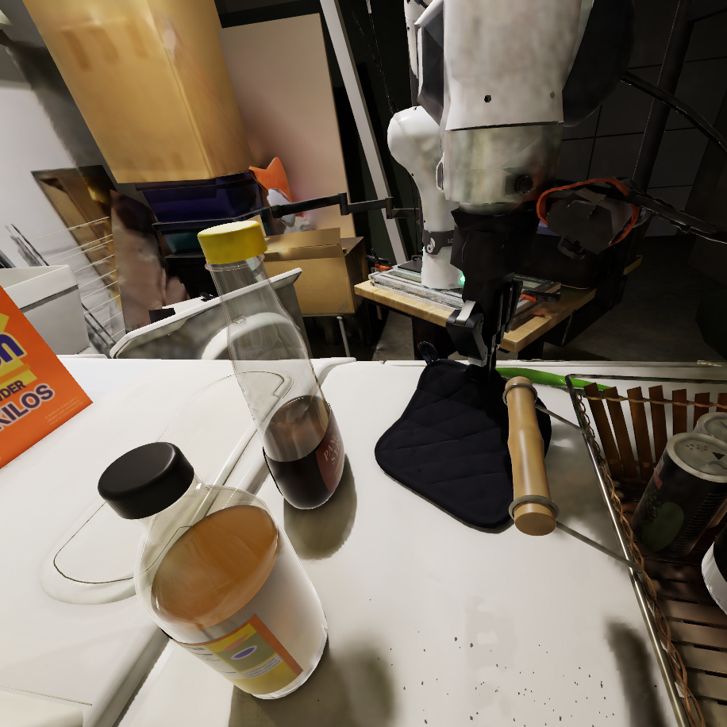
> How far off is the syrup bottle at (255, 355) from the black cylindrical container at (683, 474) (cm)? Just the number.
29.7
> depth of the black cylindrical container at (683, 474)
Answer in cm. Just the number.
18.6
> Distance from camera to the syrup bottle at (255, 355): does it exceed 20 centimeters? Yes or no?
yes
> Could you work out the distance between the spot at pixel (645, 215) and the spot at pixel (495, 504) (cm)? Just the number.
30.9
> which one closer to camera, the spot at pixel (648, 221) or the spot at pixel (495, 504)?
spot at pixel (495, 504)
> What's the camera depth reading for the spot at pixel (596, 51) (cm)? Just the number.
25.8
